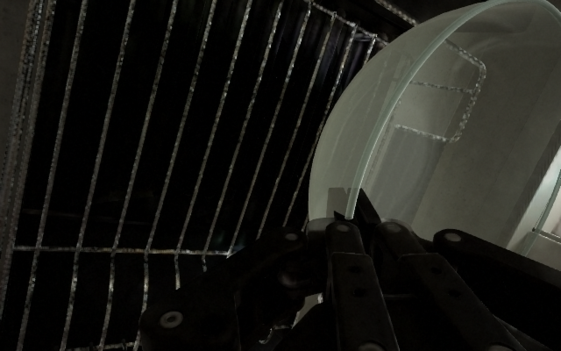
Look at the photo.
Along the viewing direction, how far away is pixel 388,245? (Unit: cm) Around 11 cm.
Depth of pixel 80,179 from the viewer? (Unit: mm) Around 272 mm.
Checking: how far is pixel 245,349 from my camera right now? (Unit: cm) Around 10 cm.
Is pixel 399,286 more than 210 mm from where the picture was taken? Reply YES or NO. NO.
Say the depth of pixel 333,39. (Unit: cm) Around 34 cm.
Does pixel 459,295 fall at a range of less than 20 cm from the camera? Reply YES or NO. YES.
